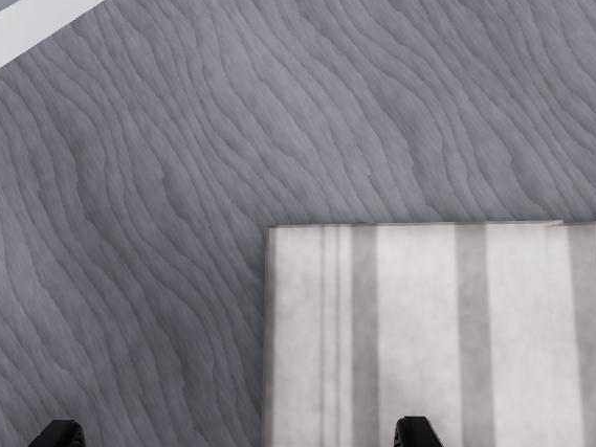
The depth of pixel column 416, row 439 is 11.7 centimetres.
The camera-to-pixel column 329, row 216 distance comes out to 17.3 centimetres.
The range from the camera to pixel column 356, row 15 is 18.4 centimetres.
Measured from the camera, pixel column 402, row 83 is 17.8 centimetres away.
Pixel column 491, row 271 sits 16.0 centimetres from the camera.
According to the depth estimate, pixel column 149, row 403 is 17.0 centimetres from the camera.
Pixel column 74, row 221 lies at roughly 18.3 centimetres from the camera.
